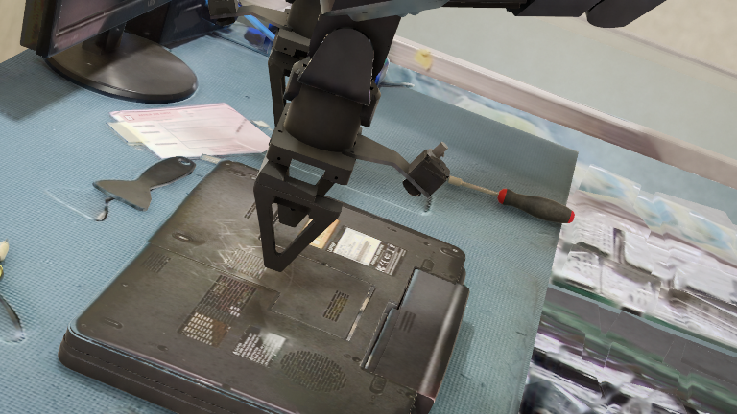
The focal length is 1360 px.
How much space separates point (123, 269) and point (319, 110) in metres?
0.192

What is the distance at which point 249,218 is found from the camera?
1177 millimetres

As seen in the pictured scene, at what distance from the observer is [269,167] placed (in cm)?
101.3

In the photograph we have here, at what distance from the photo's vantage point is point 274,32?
1649mm

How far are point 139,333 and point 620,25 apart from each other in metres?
0.678

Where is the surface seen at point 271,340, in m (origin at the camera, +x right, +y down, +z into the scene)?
(-0.072, 0.099, 1.007)

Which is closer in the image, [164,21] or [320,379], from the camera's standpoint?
[320,379]

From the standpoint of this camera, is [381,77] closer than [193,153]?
No

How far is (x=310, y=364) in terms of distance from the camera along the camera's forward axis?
99.5cm

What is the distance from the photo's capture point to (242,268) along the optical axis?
109.3 cm

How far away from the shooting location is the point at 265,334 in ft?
3.319

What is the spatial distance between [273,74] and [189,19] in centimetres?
36.4

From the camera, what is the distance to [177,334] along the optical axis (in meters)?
0.976

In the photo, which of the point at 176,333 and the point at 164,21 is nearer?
the point at 176,333

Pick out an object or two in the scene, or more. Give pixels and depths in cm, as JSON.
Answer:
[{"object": "black laptop battery", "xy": [410, 356], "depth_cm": 105.5}, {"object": "black plastic scraper", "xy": [174, 168], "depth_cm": 128.4}, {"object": "pink paper slip", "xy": [163, 128], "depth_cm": 136.2}]

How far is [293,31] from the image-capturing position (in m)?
1.272

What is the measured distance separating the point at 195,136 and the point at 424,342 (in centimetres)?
40.4

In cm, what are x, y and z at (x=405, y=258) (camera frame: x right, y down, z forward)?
(3.3, 4.5, 120.5)
